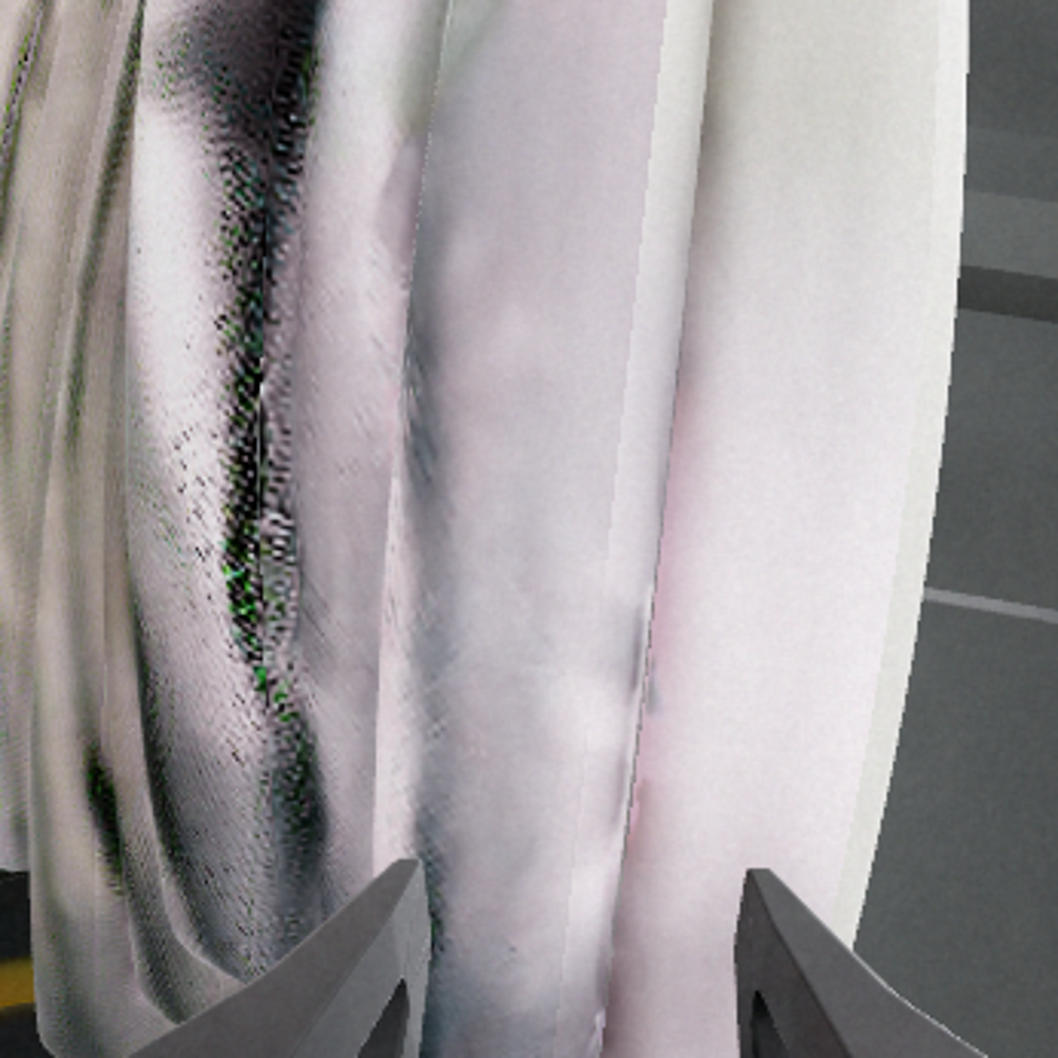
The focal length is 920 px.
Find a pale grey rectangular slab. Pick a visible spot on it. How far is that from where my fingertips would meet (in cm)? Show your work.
Where the fingertips would meet: at (583, 904), depth: about 10.8 cm
Pale grey rectangular slab: at (814, 463), depth: about 11.2 cm
Ahead = object depth - fingertip depth = 11.2 - 10.8 = 0.4 cm
Right of the fingertips: about 2.9 cm
Down from the fingertips: about -5.4 cm
Total distance = sqrt(ahead^2 + right^2 + down^2) = sqrt(0.4^2 + 2.9^2 + (-5.4)^2) = 6.1 cm
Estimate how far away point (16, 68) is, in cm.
17.9
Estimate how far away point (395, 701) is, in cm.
13.1
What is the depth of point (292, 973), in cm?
7.2
